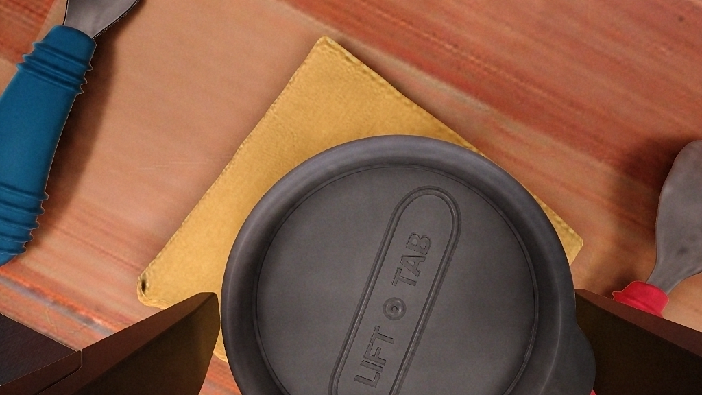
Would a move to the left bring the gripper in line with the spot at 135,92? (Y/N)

Y.

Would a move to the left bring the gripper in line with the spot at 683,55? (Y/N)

N.

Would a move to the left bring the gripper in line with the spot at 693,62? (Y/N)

N.

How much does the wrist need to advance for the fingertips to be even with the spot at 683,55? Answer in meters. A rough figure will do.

That'd be 0.06 meters.

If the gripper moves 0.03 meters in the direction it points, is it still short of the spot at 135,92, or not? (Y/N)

Y.

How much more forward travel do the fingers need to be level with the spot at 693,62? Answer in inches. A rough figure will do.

Approx. 2 inches.

